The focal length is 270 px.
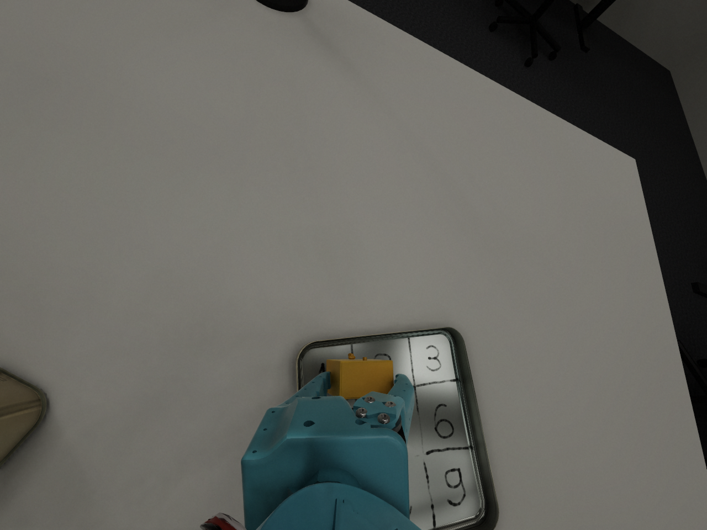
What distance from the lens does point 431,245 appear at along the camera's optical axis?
32.7 cm

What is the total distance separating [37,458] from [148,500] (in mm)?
73

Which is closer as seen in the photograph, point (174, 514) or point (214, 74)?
point (174, 514)

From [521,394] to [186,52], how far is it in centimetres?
52.6

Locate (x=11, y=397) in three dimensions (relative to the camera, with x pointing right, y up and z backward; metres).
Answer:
(-0.203, -0.079, -0.162)

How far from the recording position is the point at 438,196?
0.35m

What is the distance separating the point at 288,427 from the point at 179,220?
21.4 centimetres

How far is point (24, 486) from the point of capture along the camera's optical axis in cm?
17.0

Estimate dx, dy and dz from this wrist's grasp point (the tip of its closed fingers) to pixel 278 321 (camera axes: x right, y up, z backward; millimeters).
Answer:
(-67, 31, -43)

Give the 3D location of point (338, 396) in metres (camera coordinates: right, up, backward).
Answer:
(-0.007, -0.064, -0.132)

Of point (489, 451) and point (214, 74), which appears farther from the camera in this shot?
point (214, 74)

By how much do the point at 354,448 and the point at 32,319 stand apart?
0.810ft

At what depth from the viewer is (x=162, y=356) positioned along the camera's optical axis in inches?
8.32

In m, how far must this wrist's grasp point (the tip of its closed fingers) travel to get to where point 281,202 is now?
0.18

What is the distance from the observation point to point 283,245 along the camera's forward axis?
0.27m

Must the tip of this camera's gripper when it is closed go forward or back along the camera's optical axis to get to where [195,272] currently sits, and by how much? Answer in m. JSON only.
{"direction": "forward", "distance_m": 0.032}

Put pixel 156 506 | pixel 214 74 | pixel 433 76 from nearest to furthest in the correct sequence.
pixel 156 506, pixel 214 74, pixel 433 76

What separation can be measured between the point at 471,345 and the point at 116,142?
0.40m

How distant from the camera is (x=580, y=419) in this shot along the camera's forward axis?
32.6cm

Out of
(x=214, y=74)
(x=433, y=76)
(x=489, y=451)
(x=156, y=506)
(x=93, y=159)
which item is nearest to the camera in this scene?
(x=156, y=506)

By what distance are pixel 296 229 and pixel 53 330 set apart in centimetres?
19.5

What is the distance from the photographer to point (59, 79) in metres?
0.24

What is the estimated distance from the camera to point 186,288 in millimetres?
230

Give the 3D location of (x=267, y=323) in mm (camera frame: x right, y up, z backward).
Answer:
(-77, -52, -243)

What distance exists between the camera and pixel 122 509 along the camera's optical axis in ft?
0.59

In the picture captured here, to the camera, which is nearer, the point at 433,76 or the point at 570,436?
the point at 570,436

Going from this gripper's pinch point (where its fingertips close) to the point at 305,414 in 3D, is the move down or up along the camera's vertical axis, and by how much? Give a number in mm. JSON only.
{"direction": "up", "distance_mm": 18}
